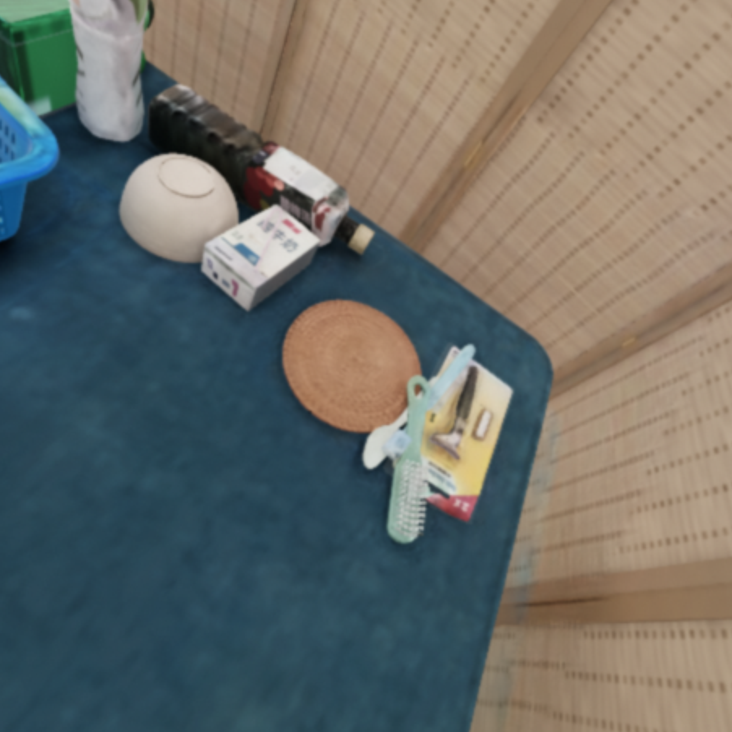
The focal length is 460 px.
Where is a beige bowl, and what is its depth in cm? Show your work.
Location: (189, 195)
Opposite edges: (141, 245), (214, 168)
Span in pixels = √((214 − 141)² + (245 − 168)²) = 106 px
Real span ≈ 10.5 cm
Depth = focal length × real span / span in pixels = 460 × 10.5 / 106 = 45.6 cm
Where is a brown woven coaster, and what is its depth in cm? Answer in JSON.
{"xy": [340, 361], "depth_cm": 47.6}
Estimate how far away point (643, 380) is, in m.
0.895
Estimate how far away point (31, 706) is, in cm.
27.3
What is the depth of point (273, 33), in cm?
104.9
